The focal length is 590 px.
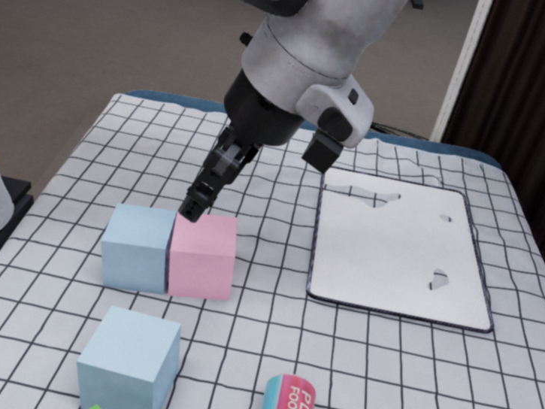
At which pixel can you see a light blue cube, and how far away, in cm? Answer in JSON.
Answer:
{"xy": [147, 246], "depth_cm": 64.1}

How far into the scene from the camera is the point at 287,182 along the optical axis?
90.7cm

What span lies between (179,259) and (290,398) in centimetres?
20.1

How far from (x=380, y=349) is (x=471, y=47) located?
60.9 centimetres

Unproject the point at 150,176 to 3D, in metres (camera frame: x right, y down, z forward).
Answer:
(-0.177, -0.041, 0.869)

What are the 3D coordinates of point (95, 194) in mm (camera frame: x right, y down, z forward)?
(-242, -14, 816)

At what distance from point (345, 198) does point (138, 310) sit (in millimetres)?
363

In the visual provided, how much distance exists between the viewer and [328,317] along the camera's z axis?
0.689m

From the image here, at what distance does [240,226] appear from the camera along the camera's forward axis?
0.803m

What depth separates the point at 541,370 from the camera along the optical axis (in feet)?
2.189

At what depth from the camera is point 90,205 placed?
794 millimetres

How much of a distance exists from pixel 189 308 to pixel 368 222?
0.302m

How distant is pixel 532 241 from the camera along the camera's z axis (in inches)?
34.17

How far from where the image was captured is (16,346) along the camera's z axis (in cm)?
59.7

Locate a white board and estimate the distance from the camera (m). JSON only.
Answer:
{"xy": [370, 274], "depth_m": 0.754}

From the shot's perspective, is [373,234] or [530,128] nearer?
[373,234]

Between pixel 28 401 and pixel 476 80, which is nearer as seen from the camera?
pixel 28 401

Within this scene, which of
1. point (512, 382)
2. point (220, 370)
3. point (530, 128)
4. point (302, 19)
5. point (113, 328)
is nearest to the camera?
point (302, 19)

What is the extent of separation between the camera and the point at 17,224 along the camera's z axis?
2.536 ft

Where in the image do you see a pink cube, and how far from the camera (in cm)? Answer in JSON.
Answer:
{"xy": [192, 252], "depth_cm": 64.4}
